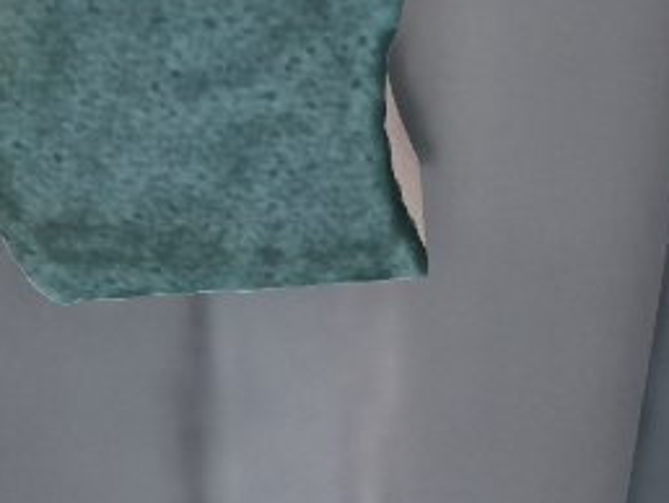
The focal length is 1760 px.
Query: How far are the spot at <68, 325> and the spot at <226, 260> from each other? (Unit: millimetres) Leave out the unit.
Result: 61
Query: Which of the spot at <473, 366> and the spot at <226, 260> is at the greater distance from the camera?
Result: spot at <473, 366>
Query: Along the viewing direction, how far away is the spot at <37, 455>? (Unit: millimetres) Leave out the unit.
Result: 359
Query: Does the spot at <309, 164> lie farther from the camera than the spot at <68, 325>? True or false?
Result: False.
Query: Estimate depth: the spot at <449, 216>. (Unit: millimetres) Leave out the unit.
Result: 319
